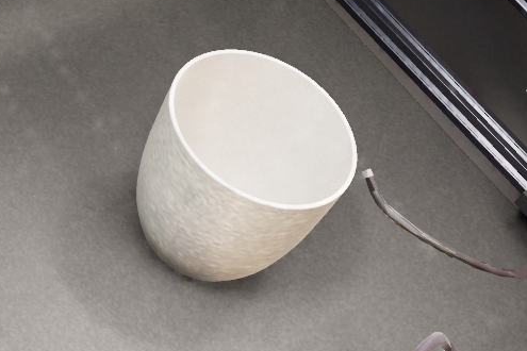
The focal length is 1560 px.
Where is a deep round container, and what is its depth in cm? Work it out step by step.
Location: (268, 178)
Edge pixels: (195, 278), (291, 66)
Size in the image = √((291 − 195)² + (278 − 66)²) = 233 px
Actual size ≈ 14.7 cm
Depth = focal length × actual size ÷ size in the image = 1560 × 14.7 ÷ 233 = 98.4 cm
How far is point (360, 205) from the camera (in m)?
1.09
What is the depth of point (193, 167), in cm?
90.2
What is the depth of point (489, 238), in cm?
112.1
